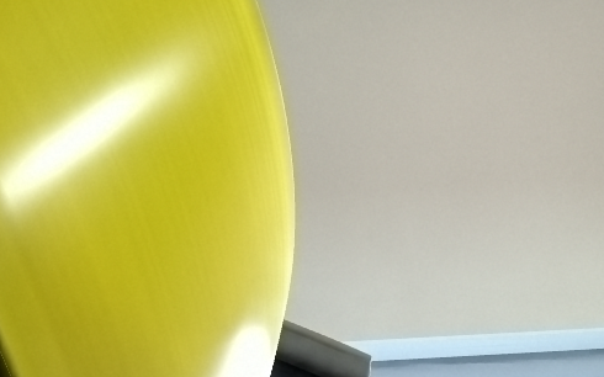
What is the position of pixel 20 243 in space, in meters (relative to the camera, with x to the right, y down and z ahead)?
(-0.017, 0.003, 0.089)

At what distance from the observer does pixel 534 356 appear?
2054 mm

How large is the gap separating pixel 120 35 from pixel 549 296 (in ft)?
6.50

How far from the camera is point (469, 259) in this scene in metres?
2.08

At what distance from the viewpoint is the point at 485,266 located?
207.7cm

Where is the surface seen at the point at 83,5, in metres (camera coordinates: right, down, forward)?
(-0.016, -0.013, 0.106)

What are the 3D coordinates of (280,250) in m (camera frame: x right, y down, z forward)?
(-0.002, 0.006, 0.143)

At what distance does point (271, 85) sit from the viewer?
5.59 inches

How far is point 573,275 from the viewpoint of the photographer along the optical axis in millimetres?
2077

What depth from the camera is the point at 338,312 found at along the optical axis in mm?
2020

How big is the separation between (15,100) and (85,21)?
14 mm

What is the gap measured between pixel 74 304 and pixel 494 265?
200.7 cm

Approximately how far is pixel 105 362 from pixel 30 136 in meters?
0.02

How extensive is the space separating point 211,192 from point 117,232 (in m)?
0.02

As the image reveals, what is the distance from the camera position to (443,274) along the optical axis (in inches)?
81.32

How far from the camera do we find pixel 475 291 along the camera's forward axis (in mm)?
2052

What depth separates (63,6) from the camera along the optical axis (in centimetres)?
10.4
